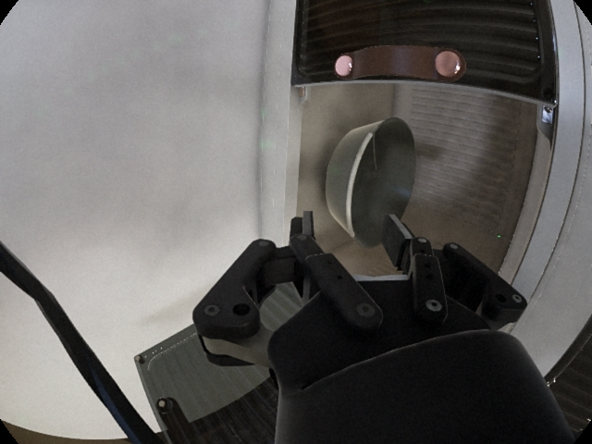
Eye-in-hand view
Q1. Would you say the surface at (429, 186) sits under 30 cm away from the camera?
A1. no

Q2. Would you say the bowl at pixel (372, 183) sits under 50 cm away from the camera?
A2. yes

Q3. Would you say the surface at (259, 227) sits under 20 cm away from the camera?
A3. no

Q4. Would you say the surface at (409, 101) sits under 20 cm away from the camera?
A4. no

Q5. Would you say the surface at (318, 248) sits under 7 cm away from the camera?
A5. no

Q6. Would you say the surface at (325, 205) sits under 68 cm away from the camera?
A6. yes

